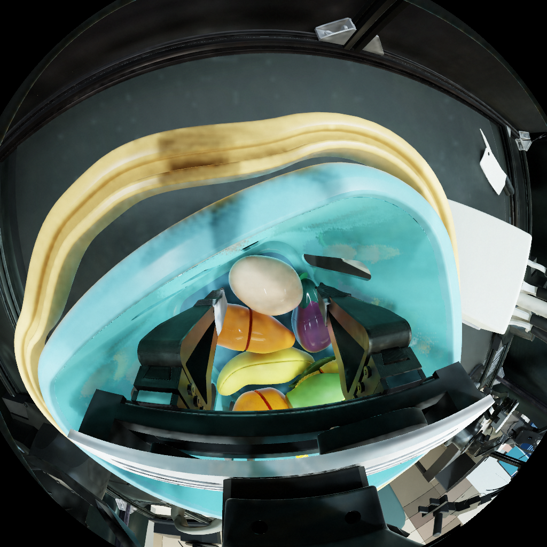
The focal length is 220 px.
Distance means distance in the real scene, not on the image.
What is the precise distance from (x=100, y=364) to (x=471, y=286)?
0.697 ft

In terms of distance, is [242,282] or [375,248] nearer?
[375,248]

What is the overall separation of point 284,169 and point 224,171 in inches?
5.49

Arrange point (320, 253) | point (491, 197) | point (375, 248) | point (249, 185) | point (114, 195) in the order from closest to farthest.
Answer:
1. point (114, 195)
2. point (375, 248)
3. point (320, 253)
4. point (249, 185)
5. point (491, 197)

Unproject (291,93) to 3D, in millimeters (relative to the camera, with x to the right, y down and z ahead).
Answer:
(16, -160, 146)

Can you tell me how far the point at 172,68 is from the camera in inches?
4.67

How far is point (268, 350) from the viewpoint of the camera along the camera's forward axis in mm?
160

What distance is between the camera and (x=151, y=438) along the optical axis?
64mm

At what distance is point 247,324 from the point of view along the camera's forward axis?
5.90 inches

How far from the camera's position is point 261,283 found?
0.138m

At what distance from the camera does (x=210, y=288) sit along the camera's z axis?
0.171m

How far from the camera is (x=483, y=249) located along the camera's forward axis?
0.091 meters

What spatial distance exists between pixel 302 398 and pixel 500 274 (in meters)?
0.170

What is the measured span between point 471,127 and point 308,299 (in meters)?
0.395

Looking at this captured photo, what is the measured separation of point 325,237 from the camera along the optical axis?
111 mm

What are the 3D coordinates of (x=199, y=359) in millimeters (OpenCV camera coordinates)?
(-41, 47, 108)

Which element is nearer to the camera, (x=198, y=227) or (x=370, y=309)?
(x=198, y=227)

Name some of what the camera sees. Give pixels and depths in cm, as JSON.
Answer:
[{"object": "toy cleaver", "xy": [490, 167], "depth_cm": 20.1}, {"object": "toy egg", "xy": [270, 275], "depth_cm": 13.9}]
